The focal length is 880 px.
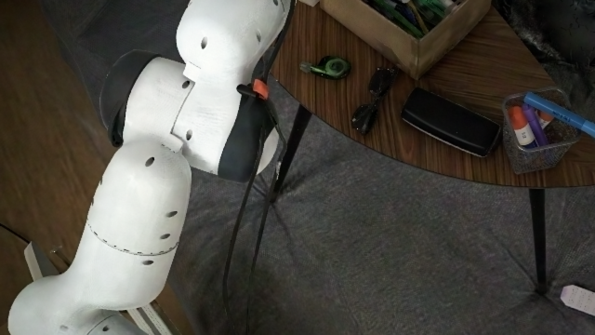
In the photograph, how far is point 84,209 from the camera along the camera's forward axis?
2.479m

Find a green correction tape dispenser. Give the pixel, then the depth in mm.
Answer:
[332,71], 1490 mm

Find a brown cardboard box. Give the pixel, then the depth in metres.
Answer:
(373,24), 1.455 metres

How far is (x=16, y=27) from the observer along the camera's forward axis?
2.790m

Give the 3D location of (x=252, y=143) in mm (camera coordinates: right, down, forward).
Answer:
(-51, -27, 1004)

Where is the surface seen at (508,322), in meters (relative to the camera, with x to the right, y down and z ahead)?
(0.420, 0.309, 1.766)

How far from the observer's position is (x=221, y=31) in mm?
980

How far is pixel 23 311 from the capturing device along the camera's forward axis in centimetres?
110.1

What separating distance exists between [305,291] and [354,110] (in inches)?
20.50

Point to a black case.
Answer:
[483,133]

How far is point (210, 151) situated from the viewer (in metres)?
1.012

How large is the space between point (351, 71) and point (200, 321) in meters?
0.791

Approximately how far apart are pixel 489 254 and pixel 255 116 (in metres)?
0.961

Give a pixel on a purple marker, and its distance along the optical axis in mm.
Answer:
(535, 131), 1339 mm

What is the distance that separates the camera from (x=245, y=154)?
100.5 cm

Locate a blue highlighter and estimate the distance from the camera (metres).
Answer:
(557,111), 1.290 metres

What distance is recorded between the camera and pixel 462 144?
54.75 inches

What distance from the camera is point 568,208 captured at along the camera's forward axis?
184.1 centimetres

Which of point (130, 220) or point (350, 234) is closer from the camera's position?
point (130, 220)

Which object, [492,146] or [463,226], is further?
[463,226]

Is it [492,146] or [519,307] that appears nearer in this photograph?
[492,146]

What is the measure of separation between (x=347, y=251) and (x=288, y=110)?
36.9cm
